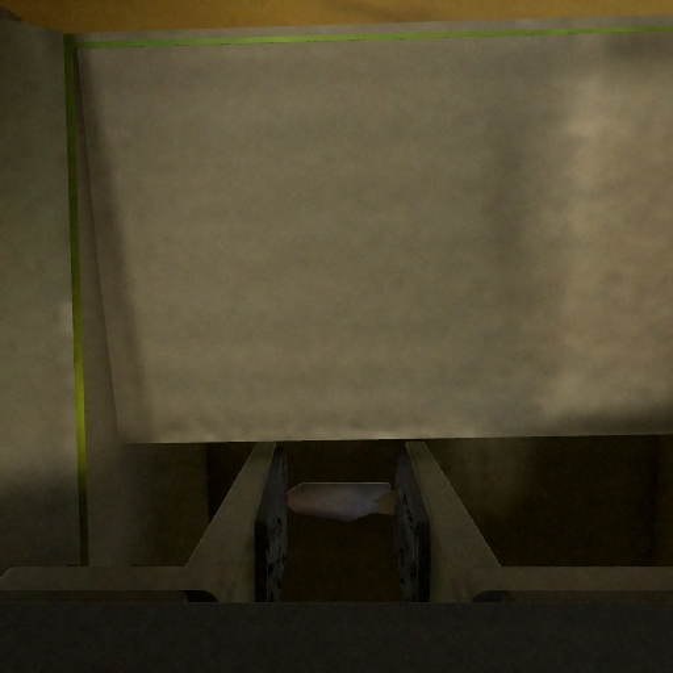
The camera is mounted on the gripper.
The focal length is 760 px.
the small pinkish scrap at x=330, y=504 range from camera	165 millimetres.
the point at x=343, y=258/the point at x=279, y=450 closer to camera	The point at x=343, y=258.
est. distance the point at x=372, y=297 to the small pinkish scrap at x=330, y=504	50 millimetres.
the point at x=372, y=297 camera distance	143 millimetres.
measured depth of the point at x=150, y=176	135 millimetres.
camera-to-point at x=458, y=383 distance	149 millimetres.
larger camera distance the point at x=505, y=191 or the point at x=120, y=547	The point at x=120, y=547.
